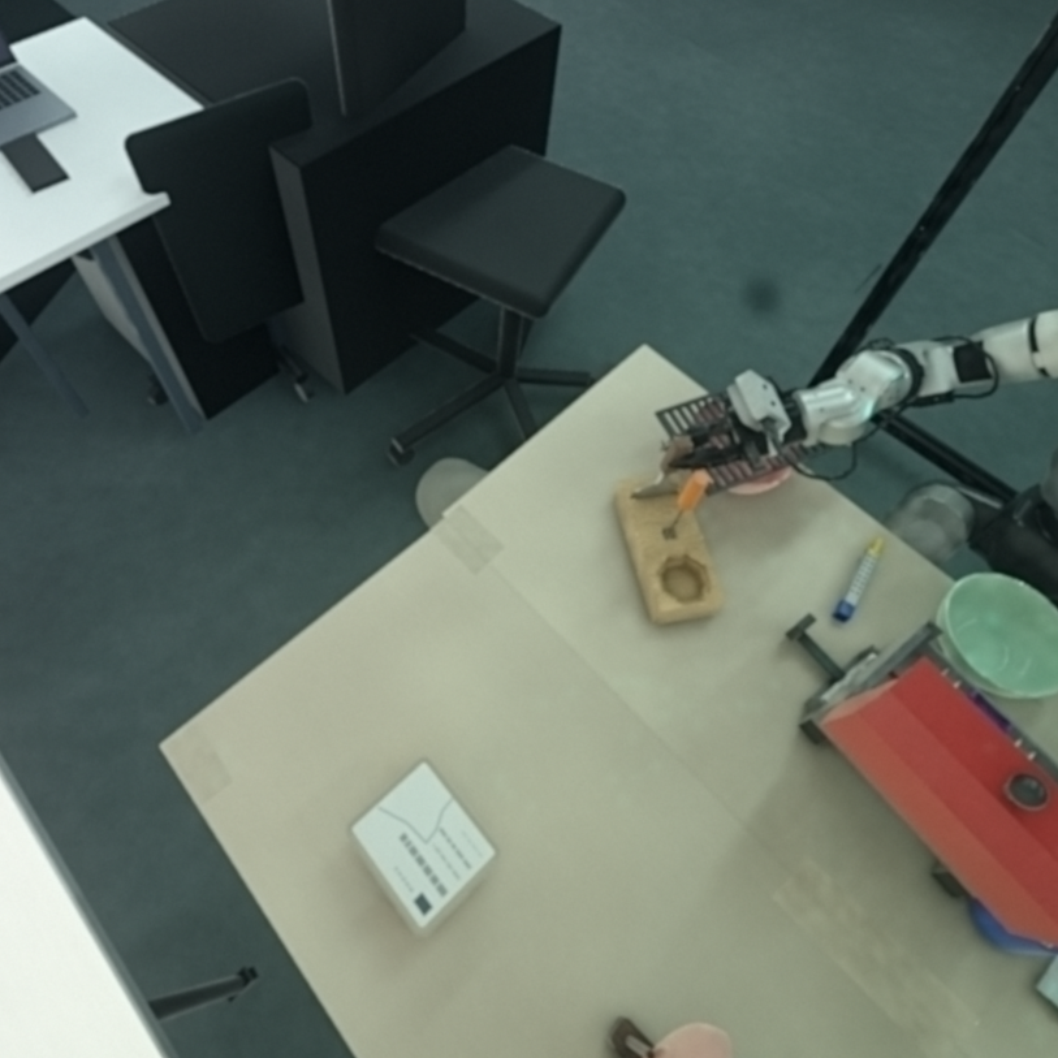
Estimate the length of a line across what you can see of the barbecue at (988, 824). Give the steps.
Physical size: about 15.5 cm
Endpoints: (932, 875), (1057, 763)
Size in pixels = sqrt((1057 - 932)^2 + (875 - 763)^2) = 168 px
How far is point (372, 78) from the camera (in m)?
1.388
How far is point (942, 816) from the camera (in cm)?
54.2
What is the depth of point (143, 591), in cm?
161.9
